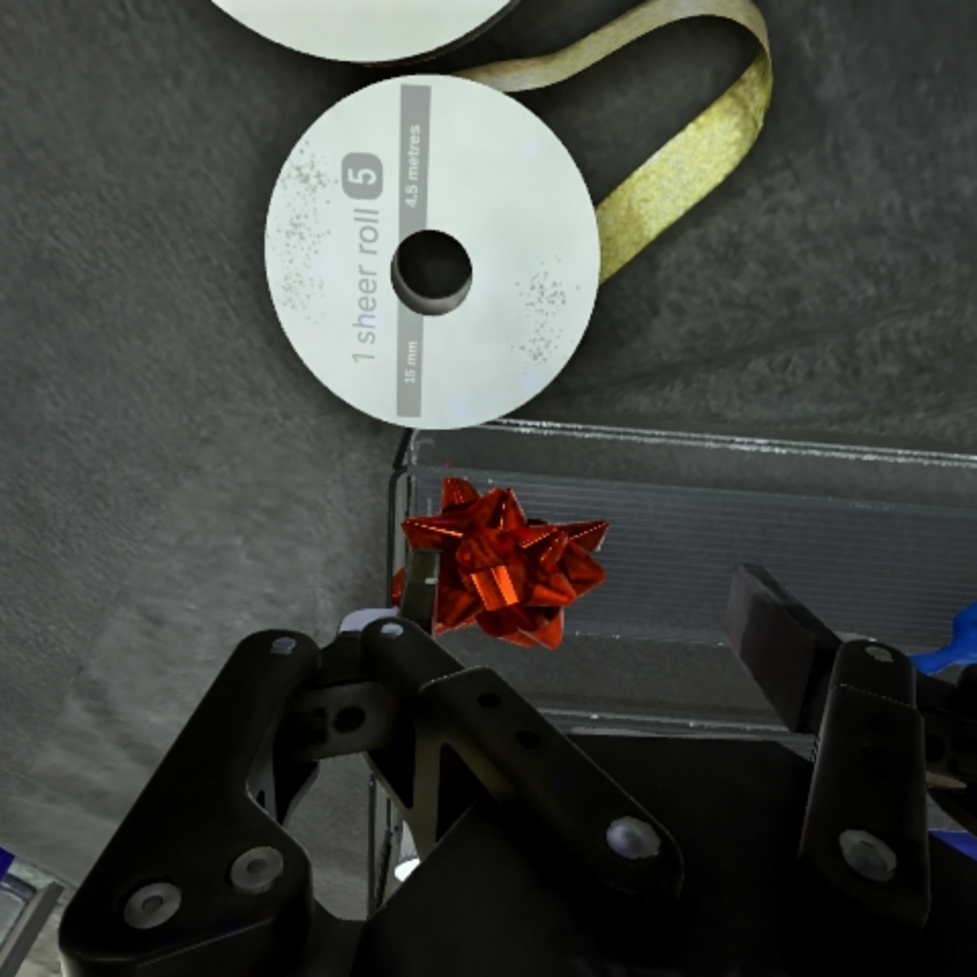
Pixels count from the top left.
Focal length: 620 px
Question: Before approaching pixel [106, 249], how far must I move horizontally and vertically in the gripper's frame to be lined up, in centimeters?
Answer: 13.1 to the left, then 8.5 up

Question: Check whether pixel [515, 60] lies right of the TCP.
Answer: no

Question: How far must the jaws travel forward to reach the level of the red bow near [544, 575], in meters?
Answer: 0.012

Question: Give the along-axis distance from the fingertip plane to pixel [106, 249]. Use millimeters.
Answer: 29

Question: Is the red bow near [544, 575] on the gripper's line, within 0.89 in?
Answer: yes

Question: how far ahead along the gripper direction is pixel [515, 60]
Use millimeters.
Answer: 14

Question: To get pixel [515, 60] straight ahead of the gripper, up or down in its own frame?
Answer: up

